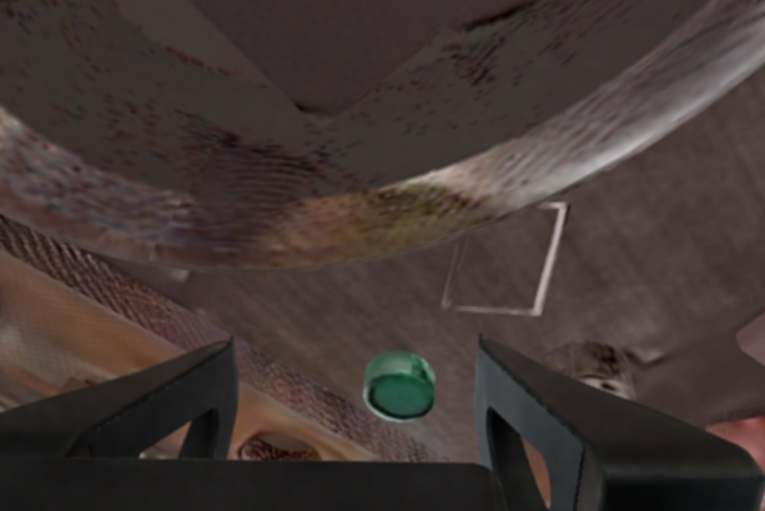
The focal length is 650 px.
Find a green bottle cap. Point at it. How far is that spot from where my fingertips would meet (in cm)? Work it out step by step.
Where the fingertips would meet: pixel (355, 364), depth ≈ 15.1 cm
Green bottle cap: pixel (389, 380), depth ≈ 25.0 cm
Ahead = object depth - fingertip depth = 25.0 - 15.1 = 9.9 cm
Right of the fingertips ≈ 1.0 cm
Down from the fingertips ≈ 2.7 cm
Straight-line distance = √(ahead² + right² + down²) = √(9.9² + 1.0² + 2.7²) = 10.3 cm
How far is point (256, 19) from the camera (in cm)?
13.9
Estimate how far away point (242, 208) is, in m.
0.148
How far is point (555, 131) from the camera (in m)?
0.129
